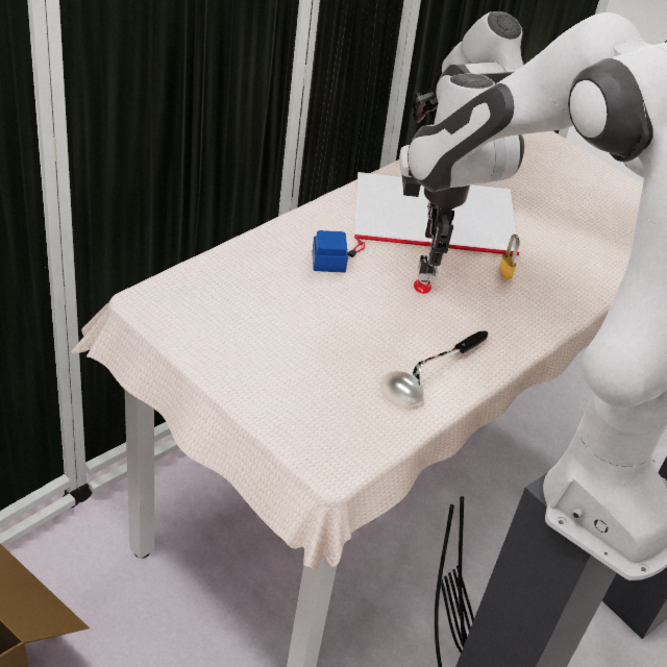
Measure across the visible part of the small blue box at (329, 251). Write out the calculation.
Real span ≈ 7.7 cm
Edge pixels: (329, 230), (329, 272)
Span in pixels = 272 - 230 = 42 px
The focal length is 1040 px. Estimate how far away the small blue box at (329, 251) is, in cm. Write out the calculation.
Distance = focal length × real span / span in pixels = 1040 × 7.7 / 42 = 190.7 cm
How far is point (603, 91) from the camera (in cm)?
118.2
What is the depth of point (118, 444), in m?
2.36
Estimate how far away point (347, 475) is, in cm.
156.8
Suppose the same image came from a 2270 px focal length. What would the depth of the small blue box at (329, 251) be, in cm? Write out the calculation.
Distance = focal length × real span / span in pixels = 2270 × 7.7 / 42 = 416.2 cm
